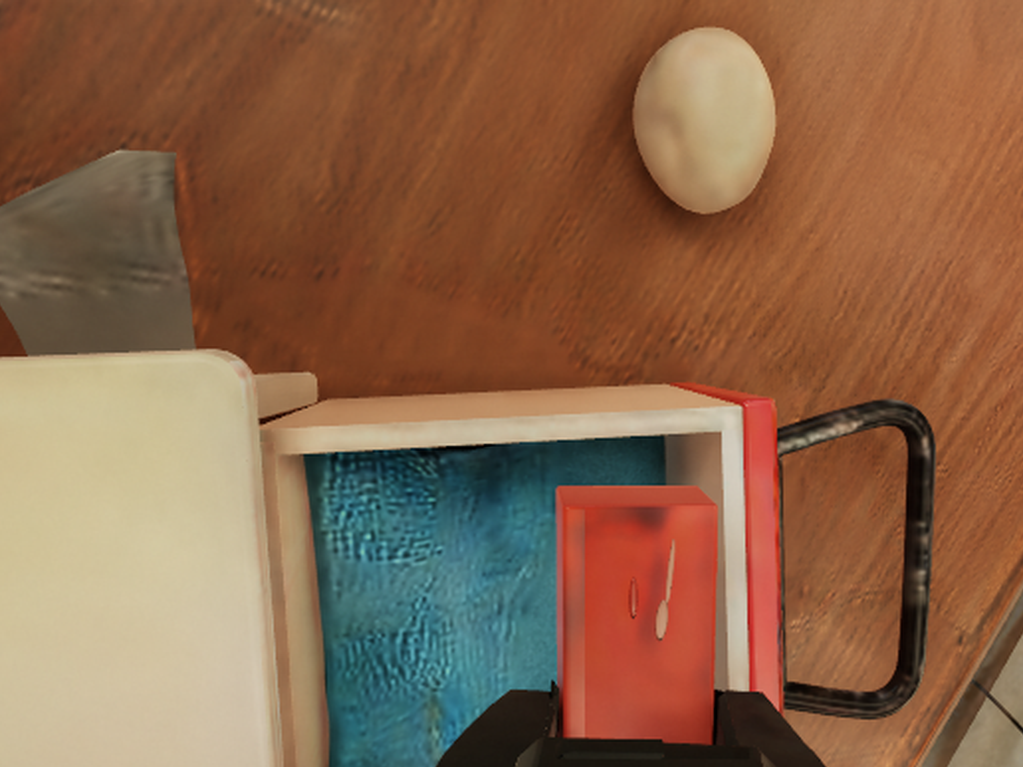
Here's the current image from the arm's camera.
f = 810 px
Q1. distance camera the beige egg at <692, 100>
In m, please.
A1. I'd estimate 0.237 m.

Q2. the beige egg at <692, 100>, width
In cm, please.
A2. 4.3 cm or so.

